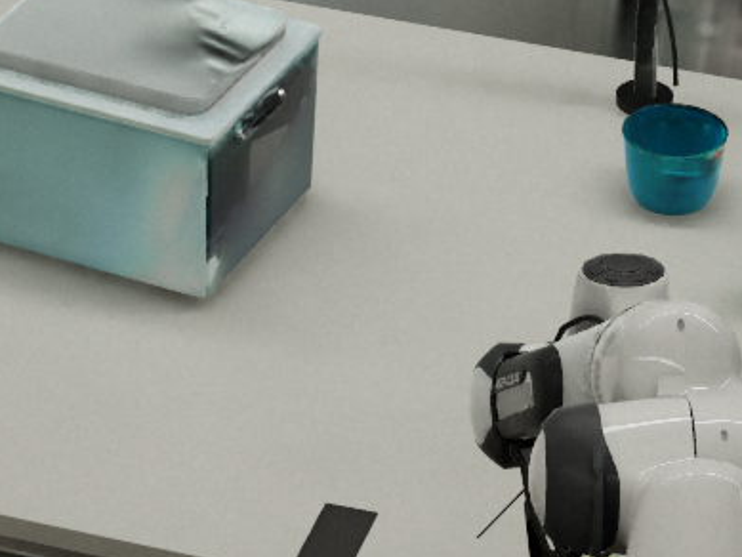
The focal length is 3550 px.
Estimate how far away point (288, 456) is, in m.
3.260
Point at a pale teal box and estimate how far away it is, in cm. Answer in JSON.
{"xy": [71, 105], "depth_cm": 342.6}
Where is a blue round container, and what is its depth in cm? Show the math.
Pixel: (660, 147)
Edge pixels: (626, 159), (722, 159)
Size in pixels = 722 − 626 = 96 px
True size ≈ 9.7 cm
Distance from the camera = focal length × true size ÷ size in pixels = 3550 × 9.7 ÷ 96 = 358.7 cm
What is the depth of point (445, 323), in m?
3.448
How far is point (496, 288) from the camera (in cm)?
350.0
